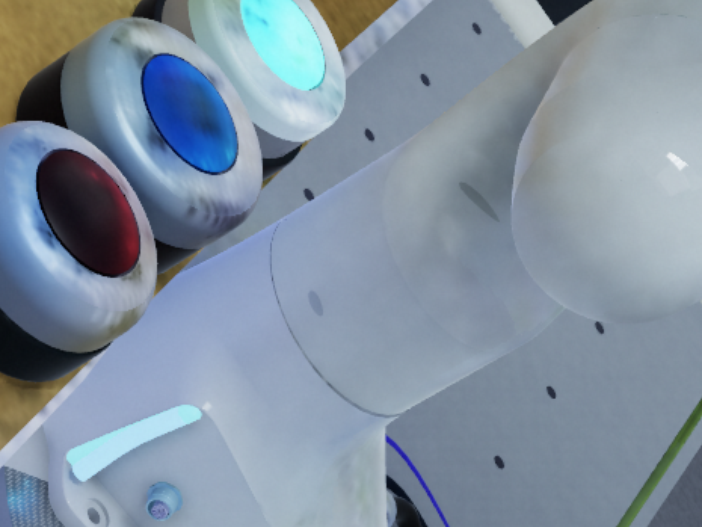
camera depth of the red button lens near 73,218 (cm):
96
distance from camera to the blue button lens near 193,136 (cm):
103
the point at 588,307 behind the turquoise button lens near 293,47 (depth) (cm):
37
